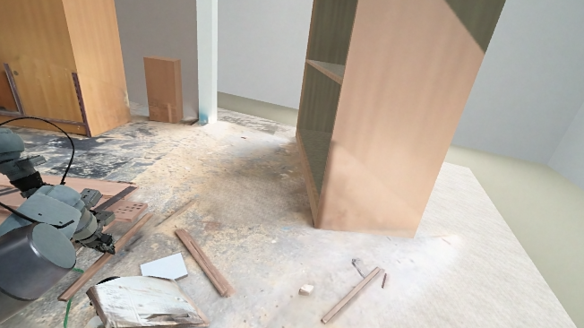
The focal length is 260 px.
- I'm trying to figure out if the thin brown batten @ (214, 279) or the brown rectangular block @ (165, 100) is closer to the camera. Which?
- The thin brown batten is the nearer one.
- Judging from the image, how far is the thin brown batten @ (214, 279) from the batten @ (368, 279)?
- 59.4 centimetres or so.
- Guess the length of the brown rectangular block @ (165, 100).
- Maybe 56.0 centimetres.
